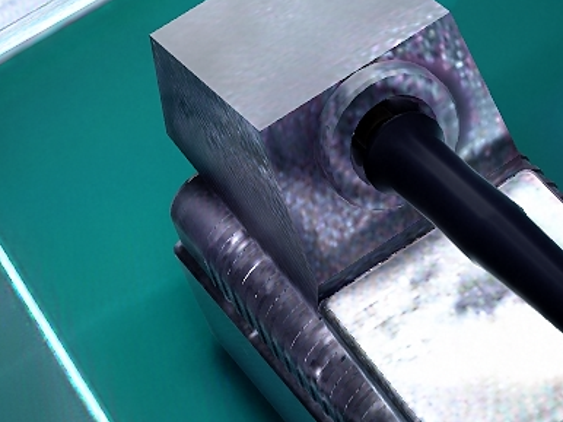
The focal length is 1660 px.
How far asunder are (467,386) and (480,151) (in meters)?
0.069

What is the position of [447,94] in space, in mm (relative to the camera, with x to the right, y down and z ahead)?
(45, -31, 447)

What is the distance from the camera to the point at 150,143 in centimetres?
63.5

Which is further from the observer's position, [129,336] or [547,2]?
[547,2]

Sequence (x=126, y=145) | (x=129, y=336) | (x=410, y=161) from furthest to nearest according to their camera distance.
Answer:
(x=126, y=145) > (x=129, y=336) > (x=410, y=161)

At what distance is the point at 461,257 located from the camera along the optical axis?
46.6 centimetres

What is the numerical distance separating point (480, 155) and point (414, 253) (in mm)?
33

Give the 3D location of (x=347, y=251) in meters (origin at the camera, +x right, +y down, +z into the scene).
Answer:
(0.018, 0.011, 0.463)

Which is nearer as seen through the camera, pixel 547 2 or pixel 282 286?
pixel 282 286

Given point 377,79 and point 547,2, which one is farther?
point 547,2

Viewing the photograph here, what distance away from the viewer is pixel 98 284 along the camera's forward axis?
1.990 feet

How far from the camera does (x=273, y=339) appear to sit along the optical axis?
1.620 ft

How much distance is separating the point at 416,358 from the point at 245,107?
82 mm

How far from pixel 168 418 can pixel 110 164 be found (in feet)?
0.360

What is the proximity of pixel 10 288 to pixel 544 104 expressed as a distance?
8.21 inches

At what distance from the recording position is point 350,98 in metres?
0.435

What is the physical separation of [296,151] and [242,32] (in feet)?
0.162

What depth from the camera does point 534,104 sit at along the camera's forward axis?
61.7 centimetres

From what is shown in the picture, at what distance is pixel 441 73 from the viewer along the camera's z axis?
1.483 ft

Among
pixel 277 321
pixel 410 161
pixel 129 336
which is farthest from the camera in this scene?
pixel 129 336

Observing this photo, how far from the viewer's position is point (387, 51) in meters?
0.442

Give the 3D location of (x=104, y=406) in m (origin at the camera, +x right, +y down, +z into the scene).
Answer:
(-0.062, 0.068, 0.581)

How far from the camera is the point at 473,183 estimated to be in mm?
414
